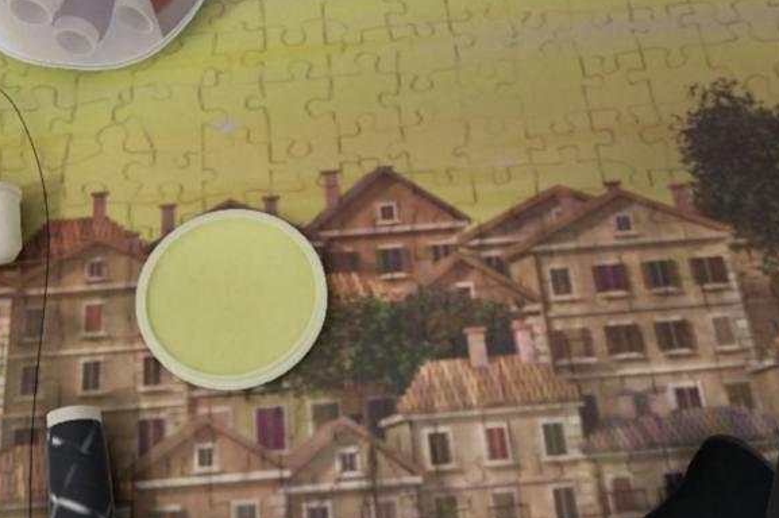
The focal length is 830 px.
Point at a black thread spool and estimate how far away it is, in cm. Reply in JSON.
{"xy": [78, 464], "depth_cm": 18.2}
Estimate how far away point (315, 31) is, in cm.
24.0
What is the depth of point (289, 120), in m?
0.229
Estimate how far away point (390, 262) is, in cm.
21.3
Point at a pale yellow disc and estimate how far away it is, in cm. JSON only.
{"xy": [208, 306], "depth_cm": 20.5}
